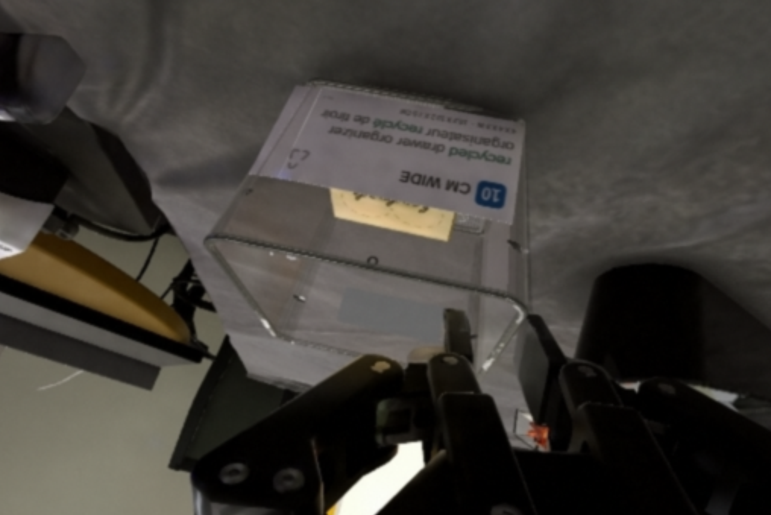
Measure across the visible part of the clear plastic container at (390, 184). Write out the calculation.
Real size ≈ 9.1 cm
Opposite edges: (232, 198), (529, 252)
Size in the image = √((529 − 232)² + (252 − 198)²) = 302 px
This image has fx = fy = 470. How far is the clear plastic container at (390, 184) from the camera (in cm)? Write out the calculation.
Distance = focal length × real size ÷ size in the image = 470 × 9.1 ÷ 302 = 14.2 cm
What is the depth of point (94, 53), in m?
0.177
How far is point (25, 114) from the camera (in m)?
0.165
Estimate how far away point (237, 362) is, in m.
1.410
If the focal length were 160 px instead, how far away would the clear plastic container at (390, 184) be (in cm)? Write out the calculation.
Distance = focal length × real size ÷ size in the image = 160 × 9.1 ÷ 302 = 4.8 cm
